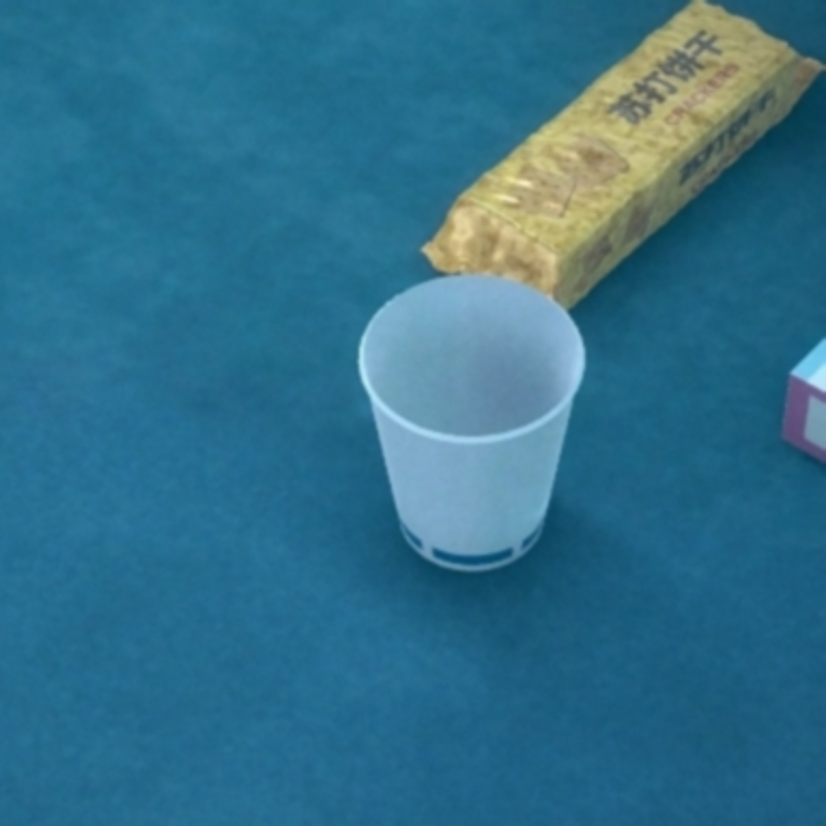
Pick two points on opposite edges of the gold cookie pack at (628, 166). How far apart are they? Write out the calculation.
True size: about 6.3 cm
Endpoints: (572, 103), (672, 215)
Apparent size = sqrt((672 - 572)^2 + (215 - 103)^2) = 150 px
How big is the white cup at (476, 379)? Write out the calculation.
True size: about 11.1 cm
Endpoints: (449, 275), (523, 554)
Apparent size = sqrt((523 - 449)^2 + (554 - 275)^2) = 289 px
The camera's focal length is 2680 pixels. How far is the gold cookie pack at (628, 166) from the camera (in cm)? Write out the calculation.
Distance = focal length * true size / apparent size = 2680 * 6.3 / 150 = 112.6 cm
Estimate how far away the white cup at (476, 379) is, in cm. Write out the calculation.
Distance = focal length * true size / apparent size = 2680 * 11.1 / 289 = 102.9 cm
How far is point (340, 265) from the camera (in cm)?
112.6
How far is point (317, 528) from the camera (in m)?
1.036
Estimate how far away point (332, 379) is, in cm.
108.5
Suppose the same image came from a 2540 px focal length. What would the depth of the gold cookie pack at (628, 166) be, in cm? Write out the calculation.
Distance = focal length * true size / apparent size = 2540 * 6.3 / 150 = 106.7 cm
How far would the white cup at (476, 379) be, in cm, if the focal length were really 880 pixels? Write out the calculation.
Distance = focal length * true size / apparent size = 880 * 11.1 / 289 = 33.8 cm
